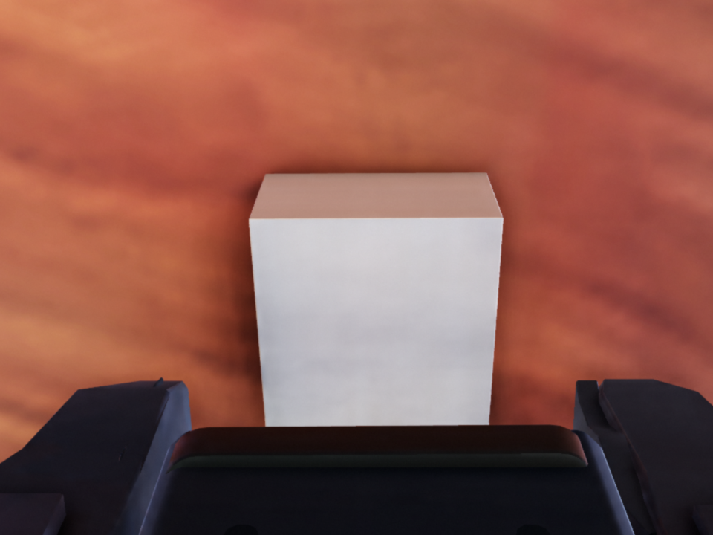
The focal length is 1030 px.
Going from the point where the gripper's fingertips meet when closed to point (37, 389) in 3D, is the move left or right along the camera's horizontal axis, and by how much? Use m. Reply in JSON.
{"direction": "left", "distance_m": 0.050}

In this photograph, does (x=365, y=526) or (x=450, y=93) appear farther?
(x=450, y=93)

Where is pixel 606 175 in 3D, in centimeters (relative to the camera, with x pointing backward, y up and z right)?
(-13.7, 1.2, 3.4)

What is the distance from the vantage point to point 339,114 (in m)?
0.135

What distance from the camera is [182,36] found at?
0.432 ft

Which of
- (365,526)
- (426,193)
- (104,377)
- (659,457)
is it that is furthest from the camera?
(104,377)

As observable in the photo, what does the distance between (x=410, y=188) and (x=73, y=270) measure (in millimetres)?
49

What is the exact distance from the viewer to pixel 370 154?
13.7 cm

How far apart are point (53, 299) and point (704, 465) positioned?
89 mm

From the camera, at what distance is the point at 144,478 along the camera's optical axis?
107 millimetres

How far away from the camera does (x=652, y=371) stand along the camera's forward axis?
14.8cm

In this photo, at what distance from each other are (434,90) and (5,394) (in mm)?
76

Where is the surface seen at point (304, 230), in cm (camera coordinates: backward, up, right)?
(-12.1, 0.4, -0.6)

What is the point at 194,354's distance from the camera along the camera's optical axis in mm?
148

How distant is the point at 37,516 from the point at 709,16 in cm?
9.8

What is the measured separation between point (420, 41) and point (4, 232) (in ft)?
0.204

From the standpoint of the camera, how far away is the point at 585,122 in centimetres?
13.5

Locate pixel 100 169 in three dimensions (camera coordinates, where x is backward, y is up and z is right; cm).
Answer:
(-13.8, 1.3, -3.4)

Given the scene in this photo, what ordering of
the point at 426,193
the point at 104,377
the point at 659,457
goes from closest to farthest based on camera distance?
the point at 659,457
the point at 426,193
the point at 104,377

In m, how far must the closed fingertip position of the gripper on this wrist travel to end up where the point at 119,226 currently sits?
0.044

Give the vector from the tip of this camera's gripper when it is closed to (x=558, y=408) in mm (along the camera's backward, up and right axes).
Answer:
(-15, 0, 27)

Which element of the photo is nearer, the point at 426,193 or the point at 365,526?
the point at 365,526

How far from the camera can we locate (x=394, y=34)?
5.16 inches

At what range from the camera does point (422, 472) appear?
62 millimetres

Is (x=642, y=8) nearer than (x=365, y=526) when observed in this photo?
No
